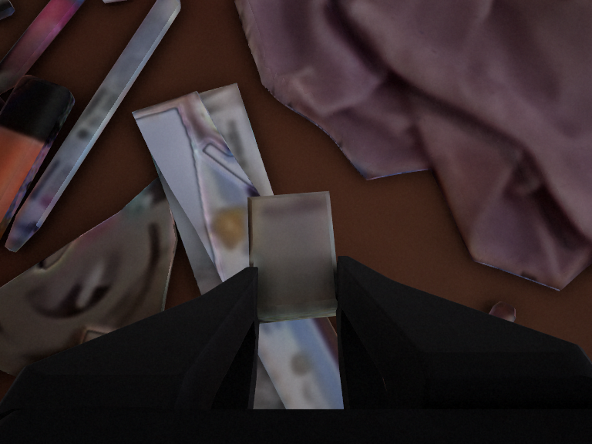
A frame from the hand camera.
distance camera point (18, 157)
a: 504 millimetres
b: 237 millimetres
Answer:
b
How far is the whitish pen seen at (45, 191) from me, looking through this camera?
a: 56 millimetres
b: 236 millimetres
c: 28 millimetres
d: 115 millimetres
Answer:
b
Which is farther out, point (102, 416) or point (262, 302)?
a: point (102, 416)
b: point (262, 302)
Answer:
b
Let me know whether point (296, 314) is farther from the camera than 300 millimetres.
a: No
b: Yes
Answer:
a
